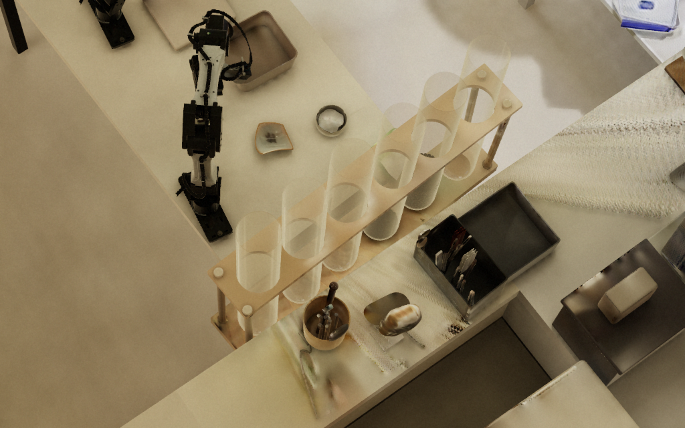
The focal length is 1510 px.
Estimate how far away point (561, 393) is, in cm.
350.0
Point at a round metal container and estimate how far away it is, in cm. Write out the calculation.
Pixel: (330, 114)
Edge pixels: (315, 120), (346, 120)
Apparent size = 346 - 315 = 31 px
Actual size ≈ 8.2 cm
Depth = focal length · actual size / apparent size = 1510 · 8.2 / 31 = 399.4 cm
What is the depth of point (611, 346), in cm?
344.4
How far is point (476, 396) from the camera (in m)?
3.837
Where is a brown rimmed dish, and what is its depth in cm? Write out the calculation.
Pixel: (265, 136)
Edge pixels: (254, 139), (287, 134)
Apparent size = √((287 - 254)² + (139 - 134)²) = 33 px
Actual size ≈ 8.8 cm
Depth = focal length · actual size / apparent size = 1510 · 8.8 / 33 = 402.7 cm
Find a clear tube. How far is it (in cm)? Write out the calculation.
Pixel: (393, 159)
Edge pixels: (377, 140), (420, 150)
Apparent size = √((420 - 377)² + (150 - 140)²) = 44 px
Actual size ≈ 10.1 cm
Depth = focal length · actual size / apparent size = 1510 · 10.1 / 44 = 346.6 cm
